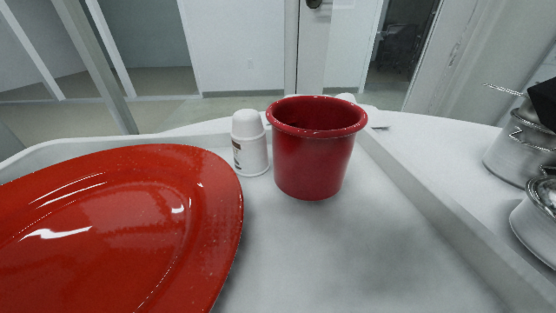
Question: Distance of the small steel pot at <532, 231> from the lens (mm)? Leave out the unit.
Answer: 150

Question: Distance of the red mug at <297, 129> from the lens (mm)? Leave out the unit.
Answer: 144

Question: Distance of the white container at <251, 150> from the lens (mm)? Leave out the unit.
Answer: 206

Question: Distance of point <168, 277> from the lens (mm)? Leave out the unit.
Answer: 131

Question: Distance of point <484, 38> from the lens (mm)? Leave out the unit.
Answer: 1055

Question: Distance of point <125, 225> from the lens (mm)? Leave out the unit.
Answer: 168

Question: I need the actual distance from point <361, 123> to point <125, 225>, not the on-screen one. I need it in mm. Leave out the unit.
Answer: 217

